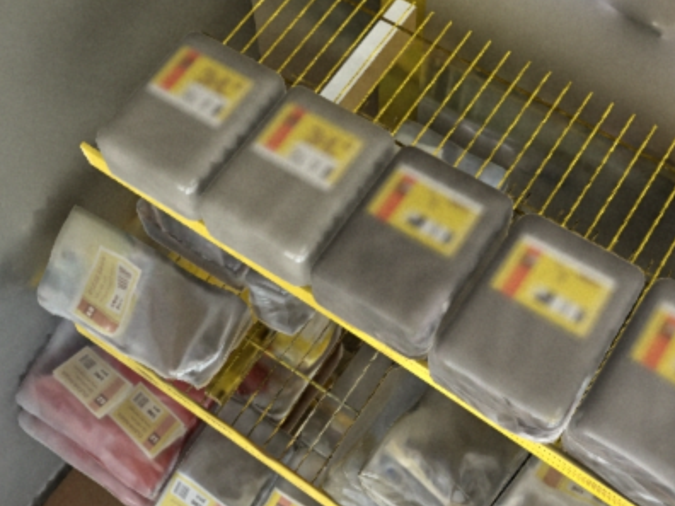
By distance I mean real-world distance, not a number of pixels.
Please estimate how far point (31, 404) lies from point (65, 408). Answer: 6 cm.
Which has more distance from the camera: point (72, 201) or point (483, 188)? Answer: Point (72, 201).
Tell me which of point (31, 404) and point (609, 7) is more distant from the lens. Answer: Point (31, 404).
I want to know how far point (14, 297) is from the camera. Answer: 125 cm.
Tell me the distance from the viewpoint to point (65, 408). Answer: 133 cm.
